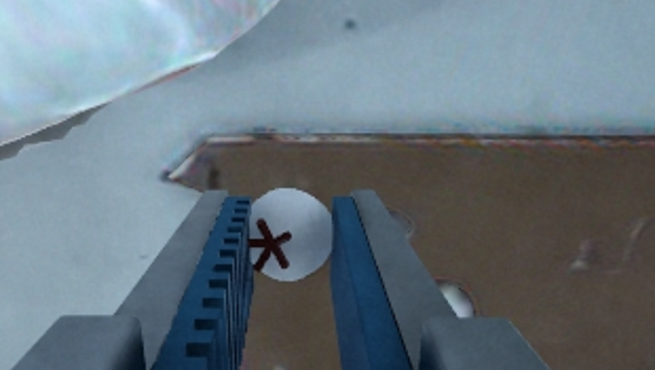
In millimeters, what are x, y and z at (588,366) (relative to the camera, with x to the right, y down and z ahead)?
(86, 61, 182)

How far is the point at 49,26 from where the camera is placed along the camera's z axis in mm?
74

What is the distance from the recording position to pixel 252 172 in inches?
6.32

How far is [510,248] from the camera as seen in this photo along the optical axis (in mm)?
165

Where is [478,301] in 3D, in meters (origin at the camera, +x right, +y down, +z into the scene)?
(0.048, 0.038, 0.174)

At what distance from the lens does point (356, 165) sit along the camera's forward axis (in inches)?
6.19

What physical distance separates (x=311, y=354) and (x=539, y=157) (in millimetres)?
101

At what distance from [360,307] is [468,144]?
0.364 feet

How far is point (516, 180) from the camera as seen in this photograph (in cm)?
15.6

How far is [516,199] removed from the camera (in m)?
0.158

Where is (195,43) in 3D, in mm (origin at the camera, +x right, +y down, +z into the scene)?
(-22, -23, 87)

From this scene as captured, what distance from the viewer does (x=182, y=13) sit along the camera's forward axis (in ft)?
0.279

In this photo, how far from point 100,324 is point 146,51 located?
57 millimetres

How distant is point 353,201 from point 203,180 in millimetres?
93

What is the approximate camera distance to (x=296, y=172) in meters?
0.160

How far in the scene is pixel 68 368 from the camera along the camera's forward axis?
2.9cm

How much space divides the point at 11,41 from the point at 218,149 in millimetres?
87
